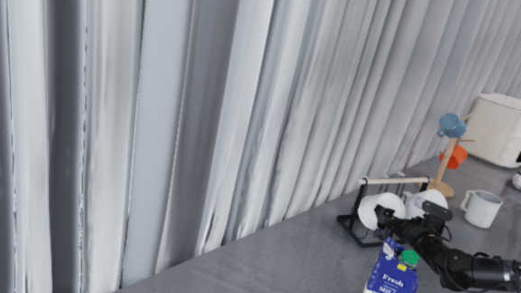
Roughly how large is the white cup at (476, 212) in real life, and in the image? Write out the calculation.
Actual size ≈ 12.0 cm
Edge pixels: (471, 223), (487, 192)
Apparent size = √((487 - 471)² + (223 - 192)²) = 35 px
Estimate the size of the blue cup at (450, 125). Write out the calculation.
Actual size ≈ 9.0 cm
Edge pixels: (439, 125), (466, 125)
Apparent size = 466 - 439 = 27 px
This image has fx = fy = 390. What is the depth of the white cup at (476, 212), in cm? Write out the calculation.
Depth = focal length × actual size / apparent size = 390 × 12.0 / 35 = 133.7 cm
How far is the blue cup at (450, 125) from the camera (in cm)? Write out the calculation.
Depth = focal length × actual size / apparent size = 390 × 9.0 / 27 = 130.0 cm
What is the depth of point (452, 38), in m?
1.33
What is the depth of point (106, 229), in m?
0.69
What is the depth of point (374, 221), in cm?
101.5
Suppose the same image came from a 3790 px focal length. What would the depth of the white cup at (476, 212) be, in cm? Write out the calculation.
Depth = focal length × actual size / apparent size = 3790 × 12.0 / 35 = 1299.4 cm
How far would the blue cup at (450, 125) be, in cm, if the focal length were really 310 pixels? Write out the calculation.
Depth = focal length × actual size / apparent size = 310 × 9.0 / 27 = 103.3 cm
